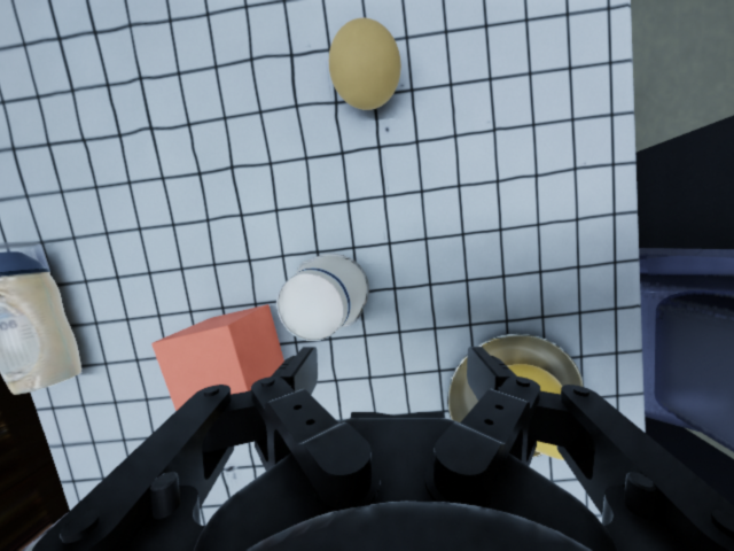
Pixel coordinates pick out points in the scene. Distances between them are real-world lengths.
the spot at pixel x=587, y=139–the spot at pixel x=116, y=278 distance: 0.496 m.
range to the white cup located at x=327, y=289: 0.199 m.
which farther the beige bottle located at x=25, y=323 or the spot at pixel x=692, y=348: The spot at pixel x=692, y=348.
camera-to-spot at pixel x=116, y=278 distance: 0.302 m.
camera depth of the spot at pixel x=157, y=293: 0.299 m.
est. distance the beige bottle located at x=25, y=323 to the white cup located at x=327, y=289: 0.300 m.
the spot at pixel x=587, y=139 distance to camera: 0.234 m.
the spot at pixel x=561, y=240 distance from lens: 0.247 m.
